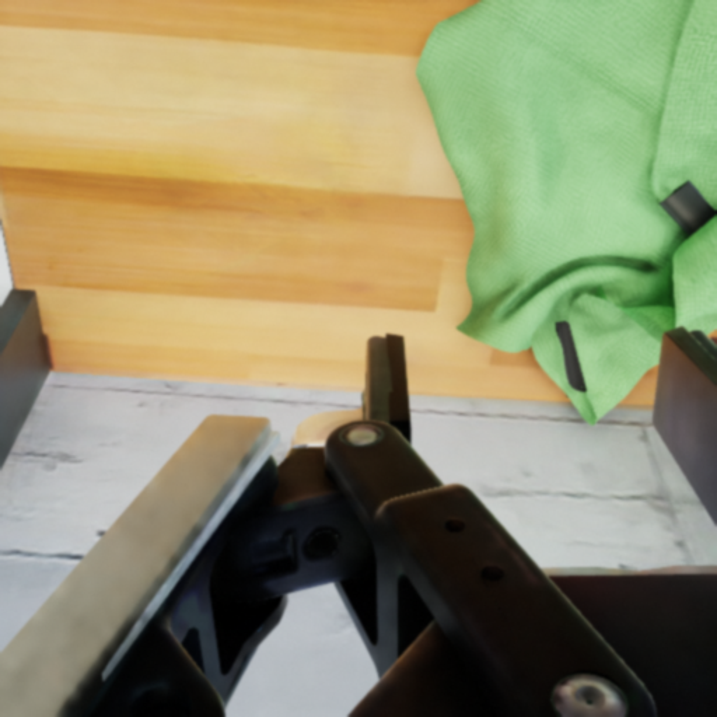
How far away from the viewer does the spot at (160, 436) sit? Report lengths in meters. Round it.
0.40 m
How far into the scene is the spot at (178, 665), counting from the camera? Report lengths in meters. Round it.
0.08 m
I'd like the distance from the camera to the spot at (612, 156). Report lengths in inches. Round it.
14 in
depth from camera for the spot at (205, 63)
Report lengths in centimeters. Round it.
34 cm
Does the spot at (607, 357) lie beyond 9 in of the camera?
yep
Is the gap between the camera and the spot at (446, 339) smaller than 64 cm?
yep
